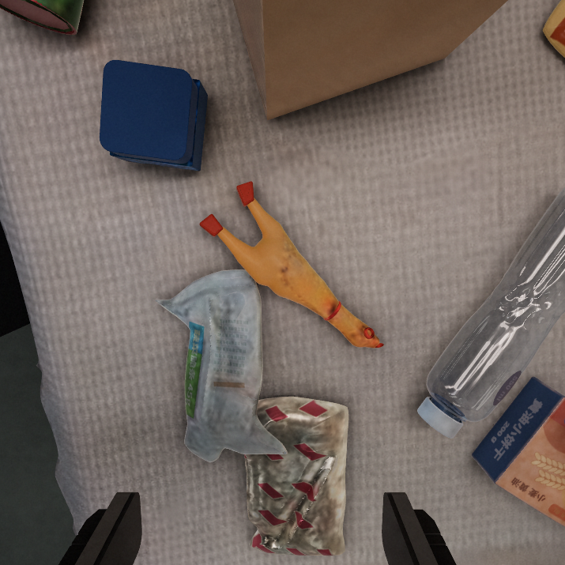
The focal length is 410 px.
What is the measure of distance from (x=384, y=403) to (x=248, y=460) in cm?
13.7

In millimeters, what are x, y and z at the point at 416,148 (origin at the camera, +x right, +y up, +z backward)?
(115, 116, -356)

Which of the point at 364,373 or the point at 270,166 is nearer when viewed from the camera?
the point at 270,166

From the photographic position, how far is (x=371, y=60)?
0.939 feet

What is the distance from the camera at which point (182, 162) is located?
31.2 centimetres

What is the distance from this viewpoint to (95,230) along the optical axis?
1.189 ft

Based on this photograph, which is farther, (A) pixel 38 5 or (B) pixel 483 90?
(B) pixel 483 90

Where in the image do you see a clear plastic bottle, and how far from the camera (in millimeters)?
[558, 235], 324 millimeters

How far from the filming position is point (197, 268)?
370mm

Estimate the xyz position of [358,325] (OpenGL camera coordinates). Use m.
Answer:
(0.067, -0.037, -0.363)

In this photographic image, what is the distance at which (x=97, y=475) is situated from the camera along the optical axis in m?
0.40

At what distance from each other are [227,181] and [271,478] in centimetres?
26.4

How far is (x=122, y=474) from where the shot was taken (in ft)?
1.32

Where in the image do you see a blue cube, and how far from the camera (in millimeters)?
(156, 103), 290 millimeters

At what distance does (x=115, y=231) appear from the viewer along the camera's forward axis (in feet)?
1.19

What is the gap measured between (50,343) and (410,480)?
0.37m

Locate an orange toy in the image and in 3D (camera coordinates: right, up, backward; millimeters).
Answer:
(277, 265), at (-4, 14, -335)

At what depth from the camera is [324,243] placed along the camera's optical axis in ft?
1.21

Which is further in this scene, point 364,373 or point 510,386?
point 364,373

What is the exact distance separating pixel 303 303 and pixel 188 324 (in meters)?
0.10
